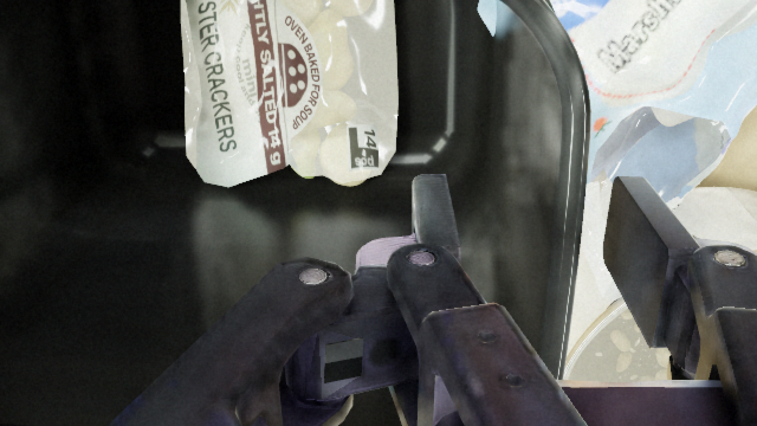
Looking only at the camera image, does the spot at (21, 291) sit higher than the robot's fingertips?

no

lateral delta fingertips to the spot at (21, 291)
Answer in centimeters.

left by 15.3

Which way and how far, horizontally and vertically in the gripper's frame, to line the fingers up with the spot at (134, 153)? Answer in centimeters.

left by 14.3, down by 4.5

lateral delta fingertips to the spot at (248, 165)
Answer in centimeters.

left by 8.9

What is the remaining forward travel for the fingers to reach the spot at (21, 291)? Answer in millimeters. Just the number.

54

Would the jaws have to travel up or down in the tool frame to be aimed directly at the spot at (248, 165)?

down

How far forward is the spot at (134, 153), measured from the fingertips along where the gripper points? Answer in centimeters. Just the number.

15.0

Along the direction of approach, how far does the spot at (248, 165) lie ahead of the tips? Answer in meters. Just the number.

0.130

